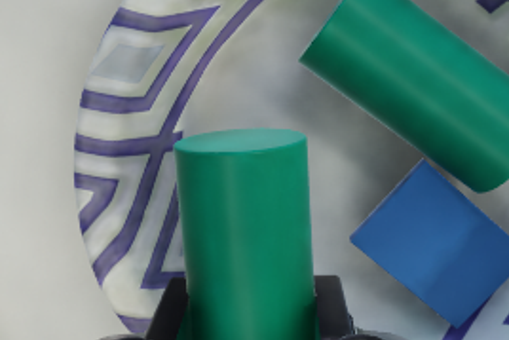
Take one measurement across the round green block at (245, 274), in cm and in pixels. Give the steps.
Physical size ≈ 2.7 cm
Edge pixels: (186, 278), (313, 271)
Size in pixels = sqrt((313 - 186)^2 + (278 - 271)^2) = 127 px
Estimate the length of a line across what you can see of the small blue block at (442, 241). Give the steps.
Physical size ≈ 2.9 cm
Edge pixels: (404, 285), (476, 205)
Size in pixels = sqrt((476 - 404)^2 + (285 - 205)^2) = 108 px
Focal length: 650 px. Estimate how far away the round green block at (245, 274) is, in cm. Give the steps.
Depth = focal length * physical size / size in pixels = 650 * 2.7 / 127 = 13.8 cm
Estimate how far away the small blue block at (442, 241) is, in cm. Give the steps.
Depth = focal length * physical size / size in pixels = 650 * 2.9 / 108 = 17.5 cm
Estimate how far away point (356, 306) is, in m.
0.193
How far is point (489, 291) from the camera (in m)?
0.179
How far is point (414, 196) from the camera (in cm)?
16.9
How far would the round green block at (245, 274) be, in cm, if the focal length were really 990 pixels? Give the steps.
Depth = focal length * physical size / size in pixels = 990 * 2.7 / 127 = 21.0 cm
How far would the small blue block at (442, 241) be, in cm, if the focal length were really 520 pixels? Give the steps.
Depth = focal length * physical size / size in pixels = 520 * 2.9 / 108 = 14.0 cm
